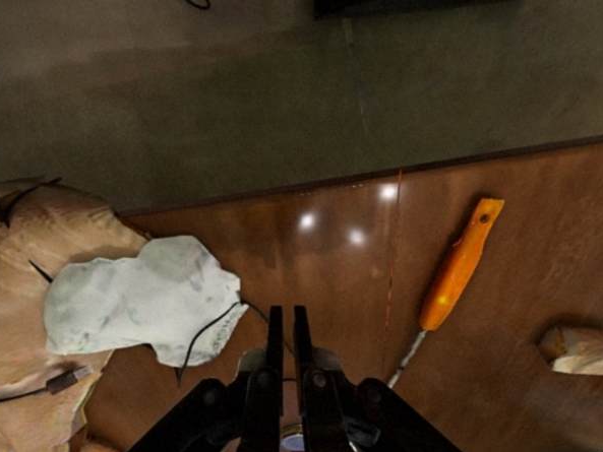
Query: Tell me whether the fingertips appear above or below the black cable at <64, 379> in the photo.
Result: In the photo, the fingertips are above the black cable at <64, 379>.
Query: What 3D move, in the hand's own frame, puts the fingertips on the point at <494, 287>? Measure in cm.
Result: In the end effector's own frame, reaching the point at <494, 287> takes a move of 16.1 cm right, 1.0 cm down and 4.1 cm forward.
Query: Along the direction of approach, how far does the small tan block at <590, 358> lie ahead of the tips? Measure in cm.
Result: About 1.3 cm.
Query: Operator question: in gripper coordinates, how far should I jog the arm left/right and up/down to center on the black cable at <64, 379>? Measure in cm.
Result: The gripper should go 20.2 cm left and 10.5 cm down.
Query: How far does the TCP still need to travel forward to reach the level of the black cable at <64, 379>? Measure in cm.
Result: Approximately 2.9 cm.
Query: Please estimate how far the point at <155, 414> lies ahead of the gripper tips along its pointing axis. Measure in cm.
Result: 4.9 cm ahead.
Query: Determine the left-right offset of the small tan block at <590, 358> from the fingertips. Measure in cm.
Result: Close to 22.6 cm right.
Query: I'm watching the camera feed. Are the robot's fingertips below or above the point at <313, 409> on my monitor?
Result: In the 2D image, the robot's fingertips are above the point at <313, 409>.
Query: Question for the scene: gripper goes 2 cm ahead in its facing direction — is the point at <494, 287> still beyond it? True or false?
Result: true
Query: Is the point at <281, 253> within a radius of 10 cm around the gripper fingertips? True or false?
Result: true
